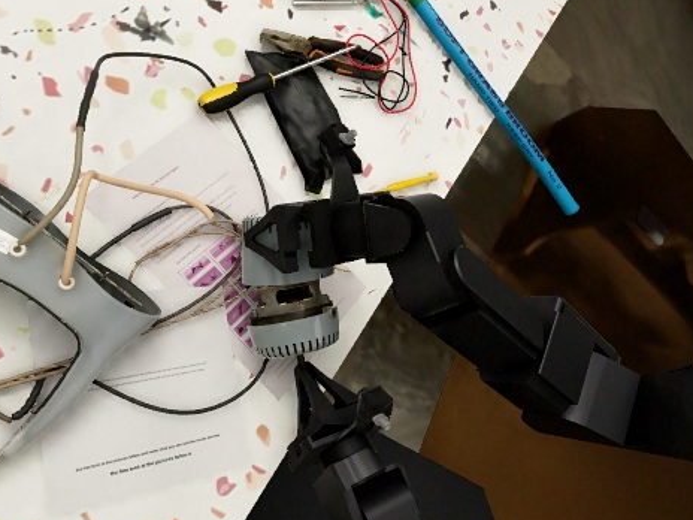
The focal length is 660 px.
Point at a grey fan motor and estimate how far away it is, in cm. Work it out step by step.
Pixel: (278, 311)
Opposite edges: (248, 331), (338, 321)
Size in pixels = sqrt((338 - 248)^2 + (331 - 321)^2) = 91 px
Actual size ≈ 9.7 cm
Distance from the camera = focal length * actual size / size in pixels = 660 * 9.7 / 91 = 70.4 cm
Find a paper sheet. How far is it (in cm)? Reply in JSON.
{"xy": [118, 455], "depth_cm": 64.3}
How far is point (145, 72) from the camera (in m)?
0.762
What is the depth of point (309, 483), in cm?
126.4
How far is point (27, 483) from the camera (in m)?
0.596
